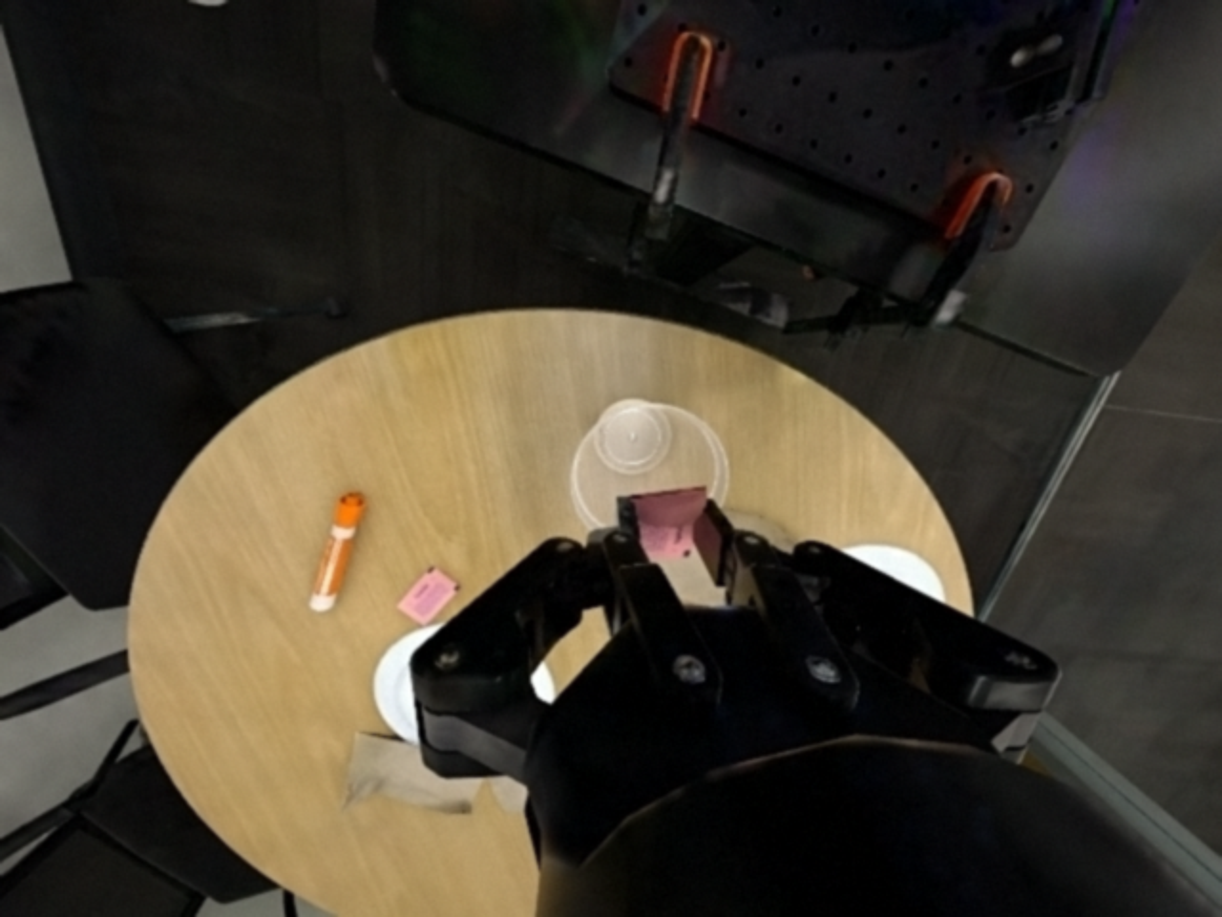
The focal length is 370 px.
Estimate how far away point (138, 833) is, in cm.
83.2
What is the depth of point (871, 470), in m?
0.34
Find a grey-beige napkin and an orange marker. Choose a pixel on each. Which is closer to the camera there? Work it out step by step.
Grey-beige napkin: at (407, 772), depth ≈ 42.8 cm
Orange marker: at (321, 589), depth ≈ 33.5 cm
Compare the depths: 33.5 < 42.8
Closer: orange marker
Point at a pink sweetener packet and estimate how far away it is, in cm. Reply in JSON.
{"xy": [419, 608], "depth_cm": 36.2}
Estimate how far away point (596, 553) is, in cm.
12.5
